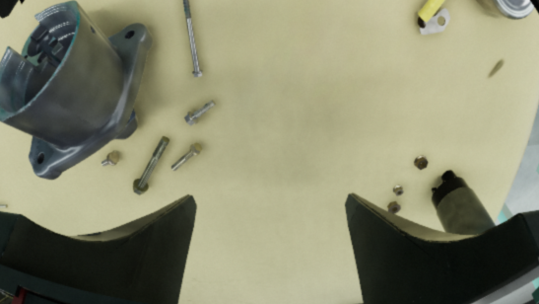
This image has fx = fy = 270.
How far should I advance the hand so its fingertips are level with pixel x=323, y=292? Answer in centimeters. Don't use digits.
three centimetres
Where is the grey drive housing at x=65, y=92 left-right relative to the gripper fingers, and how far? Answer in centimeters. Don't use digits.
left: ten centimetres
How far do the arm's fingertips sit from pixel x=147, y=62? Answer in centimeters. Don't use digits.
fourteen centimetres
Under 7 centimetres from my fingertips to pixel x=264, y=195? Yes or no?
no
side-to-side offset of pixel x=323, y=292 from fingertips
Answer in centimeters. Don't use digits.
right: nine centimetres
